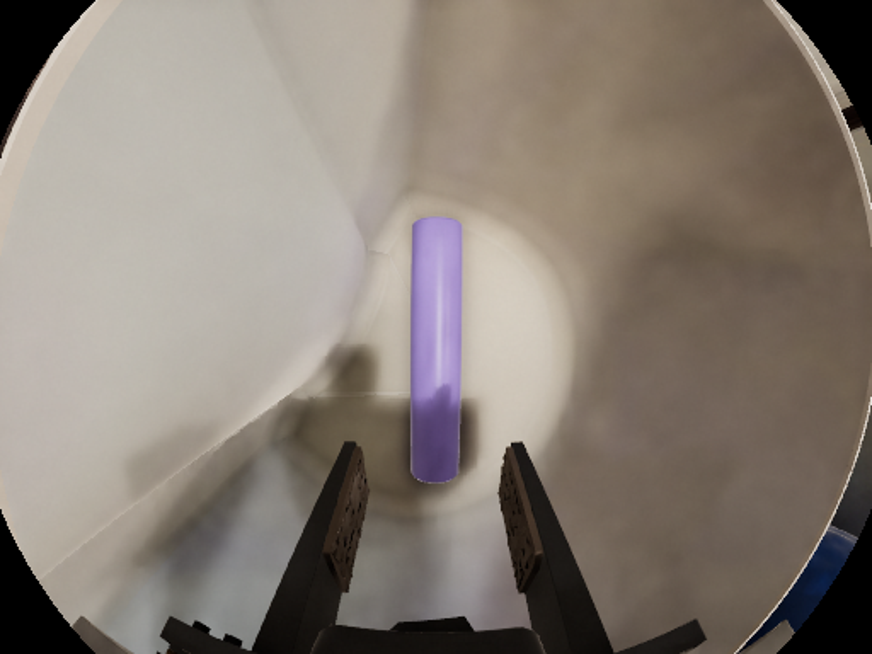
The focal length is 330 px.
Q1. Is the point at (479,230) sitting left or right of the fingertips?
A1. Pretty sure it's right.

Q2. To aim at the purple cylinder, where should the TCP go, across and up or down?
A2. The move is 0.0 centimetres to the right and 1.9 centimetres up.

Q3. how much further forward from the gripper tips to the purple cylinder
A3. I'd say 9.3 centimetres.

